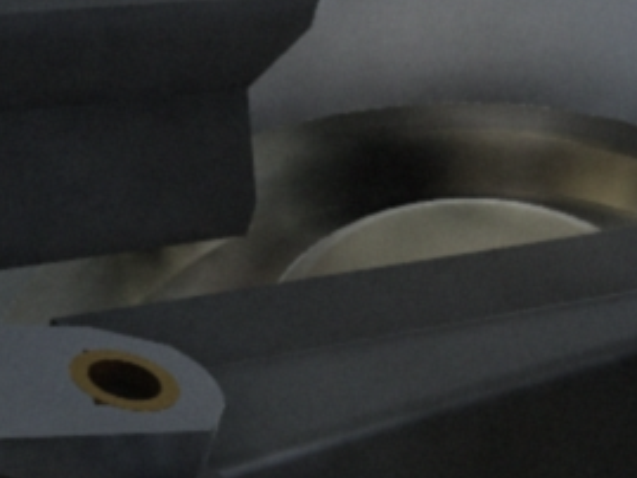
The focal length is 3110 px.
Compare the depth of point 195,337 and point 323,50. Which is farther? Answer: Point 323,50.
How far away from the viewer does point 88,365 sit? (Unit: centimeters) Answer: Approximately 16.4cm.
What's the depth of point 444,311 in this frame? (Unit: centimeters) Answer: Approximately 19.5cm.
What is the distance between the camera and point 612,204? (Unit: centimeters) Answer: Approximately 27.8cm.
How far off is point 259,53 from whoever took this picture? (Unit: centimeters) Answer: Approximately 23.9cm.
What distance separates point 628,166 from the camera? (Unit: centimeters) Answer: Approximately 27.7cm.
